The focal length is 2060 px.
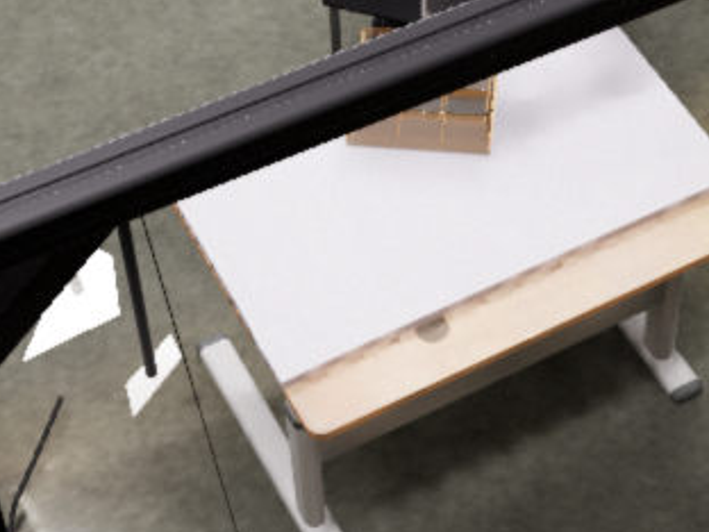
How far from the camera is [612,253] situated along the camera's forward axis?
3.22 meters

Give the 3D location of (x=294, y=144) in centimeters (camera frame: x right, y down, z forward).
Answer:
(-4.3, -8.6, 145.5)

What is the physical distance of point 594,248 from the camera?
322.8 centimetres

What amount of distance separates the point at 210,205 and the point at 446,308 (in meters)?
0.42

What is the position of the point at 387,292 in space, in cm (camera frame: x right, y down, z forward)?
(5.0, 4.0, 316.9)

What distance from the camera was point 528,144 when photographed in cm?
332.6

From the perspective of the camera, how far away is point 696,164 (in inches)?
129.50

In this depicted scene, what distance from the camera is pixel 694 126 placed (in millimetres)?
3335

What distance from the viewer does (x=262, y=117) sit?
1.43 m

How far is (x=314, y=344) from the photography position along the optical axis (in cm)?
311.8

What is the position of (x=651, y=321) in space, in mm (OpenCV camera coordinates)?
(525, 98, 3682)

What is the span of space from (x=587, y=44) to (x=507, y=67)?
1977 mm

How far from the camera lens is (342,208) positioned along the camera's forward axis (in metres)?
3.27

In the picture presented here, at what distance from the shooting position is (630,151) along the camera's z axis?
10.860ft

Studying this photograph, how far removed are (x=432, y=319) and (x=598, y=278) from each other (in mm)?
266

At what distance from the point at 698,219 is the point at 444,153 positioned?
415 mm
